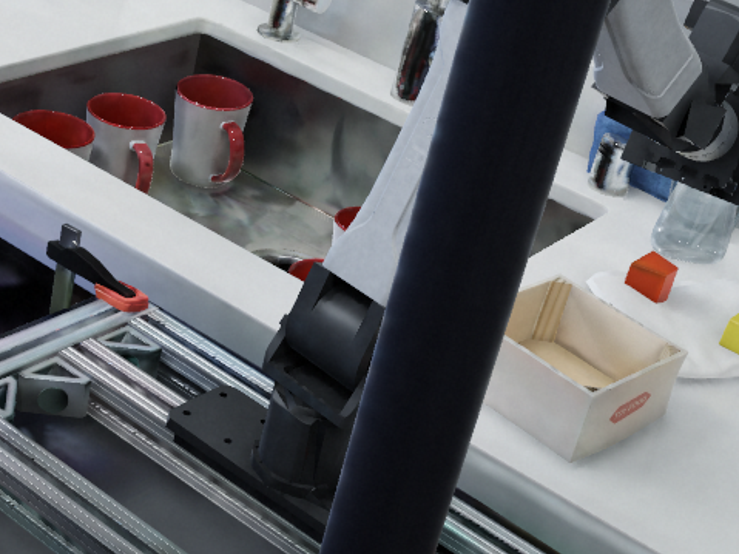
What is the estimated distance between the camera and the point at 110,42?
5.557ft

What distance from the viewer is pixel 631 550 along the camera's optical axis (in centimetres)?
109.8

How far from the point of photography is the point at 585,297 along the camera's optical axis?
1273mm

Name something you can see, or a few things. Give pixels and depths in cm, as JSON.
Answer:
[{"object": "wooden box", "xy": [588, 388], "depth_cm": 114.0}, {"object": "red white mug", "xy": [202, 150], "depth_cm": 177.2}]

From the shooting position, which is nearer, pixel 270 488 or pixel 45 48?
pixel 270 488

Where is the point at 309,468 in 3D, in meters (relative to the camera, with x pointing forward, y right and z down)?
(1.024, -0.040, 0.128)

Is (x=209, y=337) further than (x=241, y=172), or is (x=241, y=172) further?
(x=241, y=172)

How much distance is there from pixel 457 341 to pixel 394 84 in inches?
51.80

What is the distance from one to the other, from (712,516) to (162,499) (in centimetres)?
40.4

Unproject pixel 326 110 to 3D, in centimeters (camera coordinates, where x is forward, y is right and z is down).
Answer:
(176.1, -5.0, -19.3)

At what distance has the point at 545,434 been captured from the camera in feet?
3.834

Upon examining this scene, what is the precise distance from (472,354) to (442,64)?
565mm

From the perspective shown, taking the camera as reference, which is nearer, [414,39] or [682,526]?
[682,526]

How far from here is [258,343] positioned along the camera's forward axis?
48.92 inches

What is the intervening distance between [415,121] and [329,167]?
806mm

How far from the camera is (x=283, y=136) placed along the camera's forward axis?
1.806m

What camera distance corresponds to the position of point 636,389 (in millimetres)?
1183

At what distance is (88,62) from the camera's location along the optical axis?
1679mm
